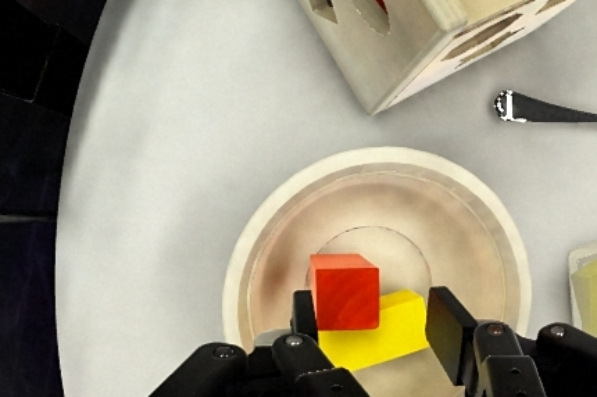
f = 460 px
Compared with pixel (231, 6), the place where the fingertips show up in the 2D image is lower.
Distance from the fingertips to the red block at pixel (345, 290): 3 cm.
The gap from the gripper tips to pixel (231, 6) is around 20 cm.
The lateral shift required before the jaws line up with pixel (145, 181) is 12 cm to the left.
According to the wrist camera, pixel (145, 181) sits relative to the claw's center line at 3 cm up.
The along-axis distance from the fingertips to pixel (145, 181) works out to 11 cm.
